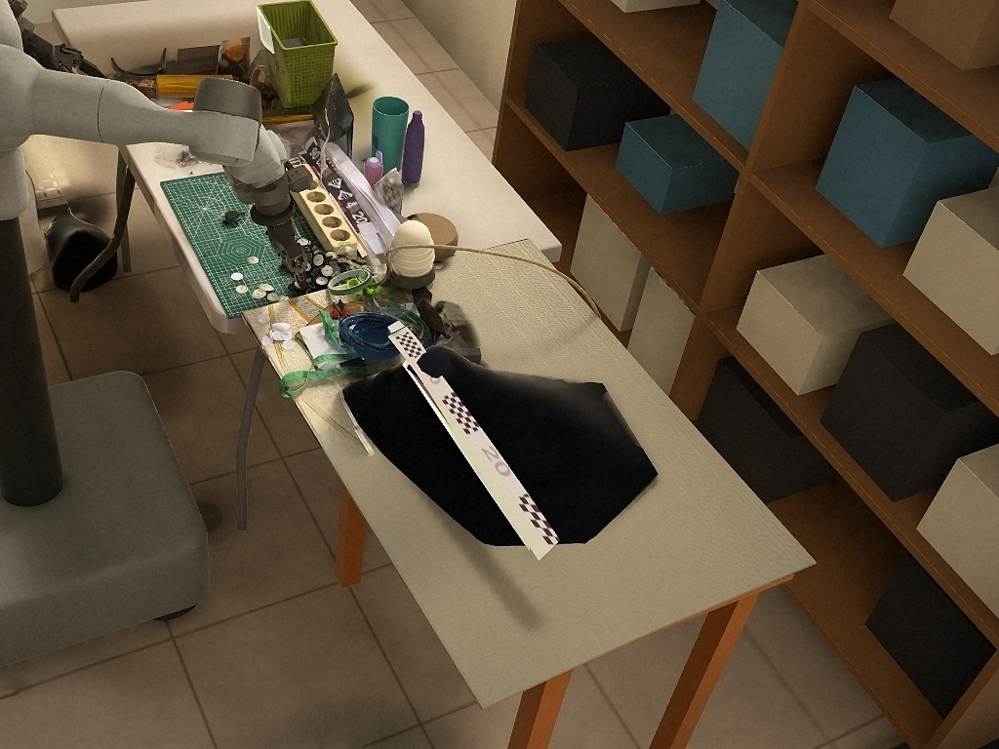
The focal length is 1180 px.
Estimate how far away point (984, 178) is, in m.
2.40
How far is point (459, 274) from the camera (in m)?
2.32
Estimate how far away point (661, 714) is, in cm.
258.2
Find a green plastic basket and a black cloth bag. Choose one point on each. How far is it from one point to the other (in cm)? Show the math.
Green plastic basket: pixel (299, 44), depth ≈ 272.1 cm
Black cloth bag: pixel (580, 465), depth ≈ 194.0 cm
Gap in the image plane ≈ 108.5 cm
Depth gap = 272.1 − 194.0 = 78.1 cm
Total distance = √(gap in the image plane² + depth gap²) = √(108.5² + 78.1²) = 133.7 cm
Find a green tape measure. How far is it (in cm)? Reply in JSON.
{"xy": [289, 377], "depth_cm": 205.6}
